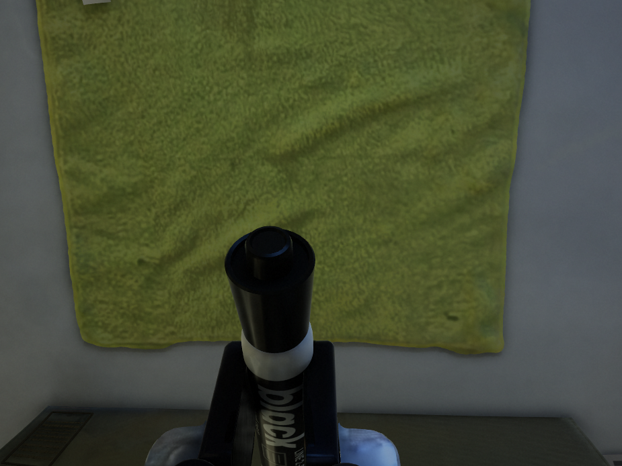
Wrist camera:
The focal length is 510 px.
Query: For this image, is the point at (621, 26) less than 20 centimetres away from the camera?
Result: No.
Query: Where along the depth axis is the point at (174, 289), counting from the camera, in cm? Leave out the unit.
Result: 41.9
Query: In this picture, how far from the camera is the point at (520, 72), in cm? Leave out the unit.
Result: 38.0
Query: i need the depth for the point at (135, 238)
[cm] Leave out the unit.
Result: 41.0
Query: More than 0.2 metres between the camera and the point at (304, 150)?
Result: Yes.
